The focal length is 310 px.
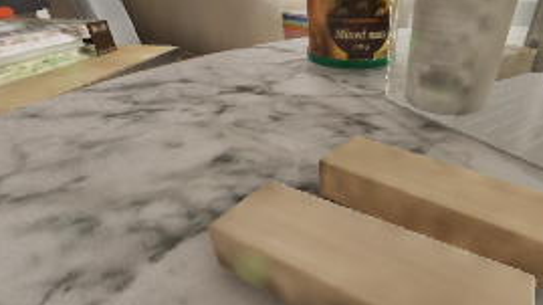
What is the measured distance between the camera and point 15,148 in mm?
176

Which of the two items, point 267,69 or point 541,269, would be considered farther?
point 267,69

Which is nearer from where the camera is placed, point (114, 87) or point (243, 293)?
point (243, 293)

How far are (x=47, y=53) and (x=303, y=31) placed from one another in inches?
59.01

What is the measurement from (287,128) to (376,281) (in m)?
0.117

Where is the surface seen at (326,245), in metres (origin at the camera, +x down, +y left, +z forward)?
(0.022, -0.014, 0.070)

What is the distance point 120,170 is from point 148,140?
1.08 inches

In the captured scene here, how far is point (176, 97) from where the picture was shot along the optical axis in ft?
0.738

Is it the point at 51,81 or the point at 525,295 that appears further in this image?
the point at 51,81

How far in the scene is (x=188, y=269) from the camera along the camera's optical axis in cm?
9.2

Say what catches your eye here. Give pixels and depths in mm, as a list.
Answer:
- wooden block (319, 267): 65 mm

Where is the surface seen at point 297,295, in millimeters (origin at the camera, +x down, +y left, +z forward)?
(34, -8, 70)

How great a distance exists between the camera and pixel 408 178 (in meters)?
0.088

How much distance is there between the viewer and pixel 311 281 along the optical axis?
6.4 centimetres

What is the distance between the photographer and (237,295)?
0.266 ft

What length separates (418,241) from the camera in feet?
0.216

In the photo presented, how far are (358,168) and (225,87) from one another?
0.524 ft

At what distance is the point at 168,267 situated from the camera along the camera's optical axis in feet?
0.309
